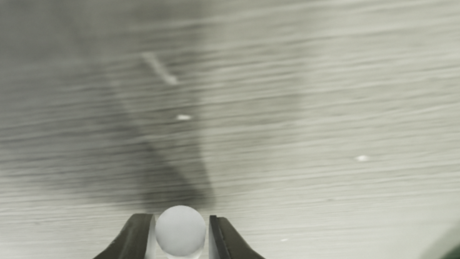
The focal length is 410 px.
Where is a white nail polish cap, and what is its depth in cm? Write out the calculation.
Position in the image: (175, 240)
Edge pixels: (155, 235), (205, 235)
Span in the image = 205 - 155 = 50 px
Real span ≈ 1.5 cm
Distance from the camera = focal length * real span / span in the image = 410 * 1.5 / 50 = 12.3 cm
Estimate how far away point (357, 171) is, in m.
0.13
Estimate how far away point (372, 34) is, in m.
0.08
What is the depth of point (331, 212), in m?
0.16
